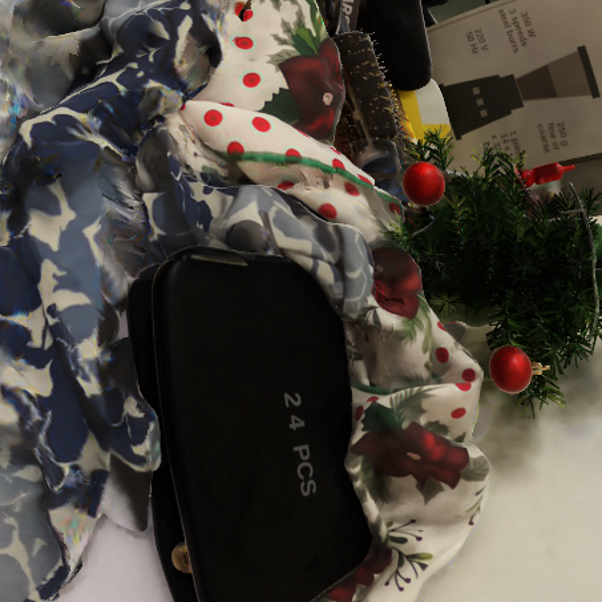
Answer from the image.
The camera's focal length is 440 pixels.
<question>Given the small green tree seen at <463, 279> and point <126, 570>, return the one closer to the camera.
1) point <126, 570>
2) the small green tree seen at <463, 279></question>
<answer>1</answer>
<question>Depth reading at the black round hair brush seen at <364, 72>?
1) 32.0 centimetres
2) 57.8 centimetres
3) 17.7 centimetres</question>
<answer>1</answer>
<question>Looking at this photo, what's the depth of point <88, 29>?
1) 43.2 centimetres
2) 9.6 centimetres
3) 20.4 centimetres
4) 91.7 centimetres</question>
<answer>3</answer>
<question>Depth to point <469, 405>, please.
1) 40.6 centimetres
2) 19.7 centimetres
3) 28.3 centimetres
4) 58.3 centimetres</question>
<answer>3</answer>
